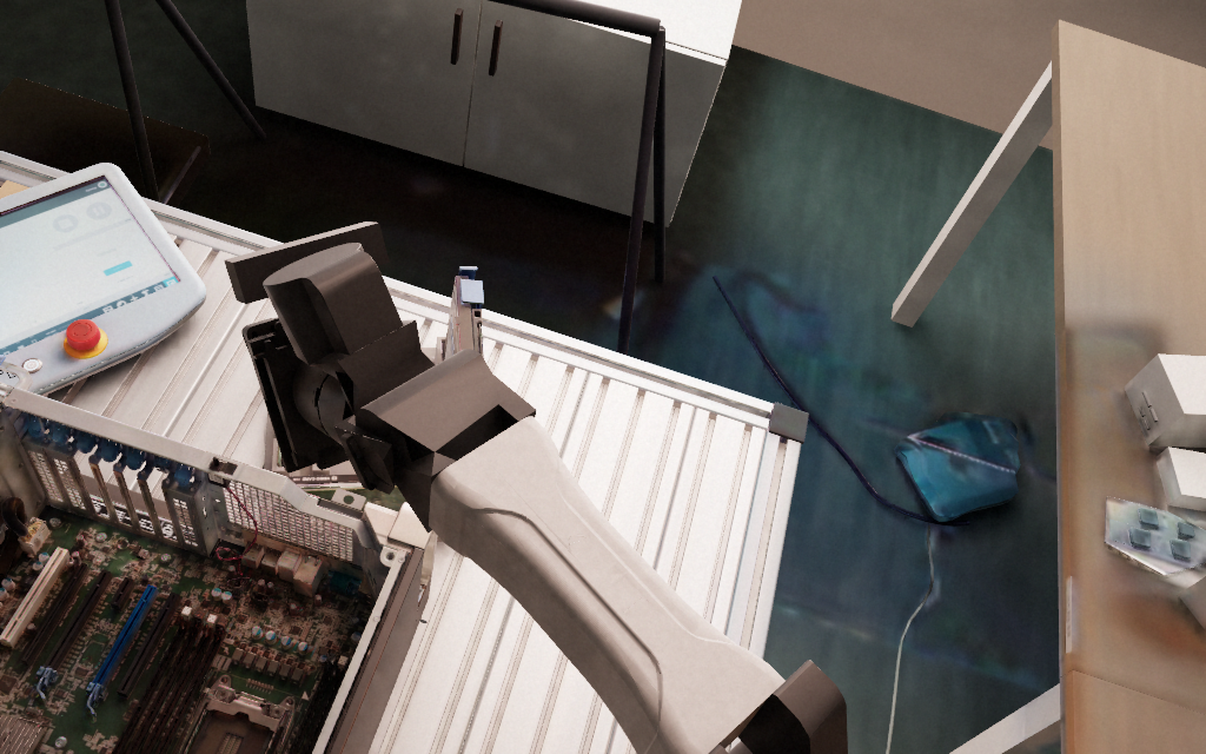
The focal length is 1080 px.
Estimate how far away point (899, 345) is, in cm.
239.5
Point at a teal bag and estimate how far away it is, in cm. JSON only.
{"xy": [974, 457], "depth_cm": 219.0}
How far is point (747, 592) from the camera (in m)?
1.050
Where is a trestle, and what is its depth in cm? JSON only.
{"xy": [638, 22], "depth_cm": 174.1}
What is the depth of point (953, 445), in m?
2.197
